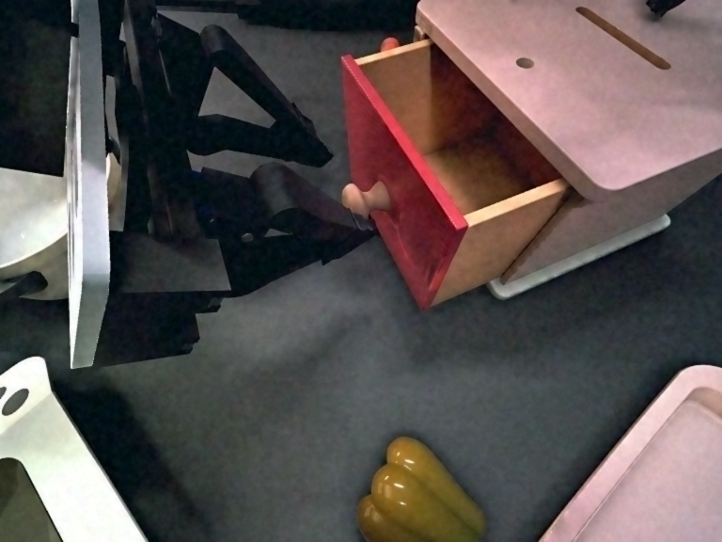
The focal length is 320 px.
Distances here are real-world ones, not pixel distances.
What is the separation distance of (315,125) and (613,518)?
335 mm

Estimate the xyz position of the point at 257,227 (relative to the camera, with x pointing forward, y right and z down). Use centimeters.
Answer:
(9.1, -3.0, -1.3)

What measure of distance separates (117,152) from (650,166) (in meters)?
0.301

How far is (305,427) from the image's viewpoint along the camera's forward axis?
181mm

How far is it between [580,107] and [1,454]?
11.92 inches

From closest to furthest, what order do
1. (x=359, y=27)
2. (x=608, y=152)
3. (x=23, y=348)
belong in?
(x=608, y=152) < (x=23, y=348) < (x=359, y=27)

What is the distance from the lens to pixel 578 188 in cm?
12.2

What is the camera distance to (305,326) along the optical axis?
20.7cm

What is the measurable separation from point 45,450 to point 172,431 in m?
0.052

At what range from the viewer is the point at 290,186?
0.315 feet

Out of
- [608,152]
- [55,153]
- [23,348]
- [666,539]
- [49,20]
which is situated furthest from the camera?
[23,348]

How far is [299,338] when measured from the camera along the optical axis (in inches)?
8.03

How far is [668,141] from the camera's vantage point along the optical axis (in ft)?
0.404

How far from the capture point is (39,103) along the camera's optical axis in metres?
0.077

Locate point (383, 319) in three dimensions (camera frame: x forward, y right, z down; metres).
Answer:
(0.208, 0.014, 0.032)

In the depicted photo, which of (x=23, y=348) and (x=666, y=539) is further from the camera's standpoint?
(x=23, y=348)

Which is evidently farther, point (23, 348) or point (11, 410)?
point (23, 348)

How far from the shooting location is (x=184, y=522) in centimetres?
16.3

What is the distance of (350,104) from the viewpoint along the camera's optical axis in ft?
0.605

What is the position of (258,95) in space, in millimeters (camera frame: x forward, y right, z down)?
(146, -47, -81)

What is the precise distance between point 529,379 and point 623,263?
113 mm

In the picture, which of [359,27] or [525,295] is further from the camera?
[359,27]

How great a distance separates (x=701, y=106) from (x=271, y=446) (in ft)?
0.844
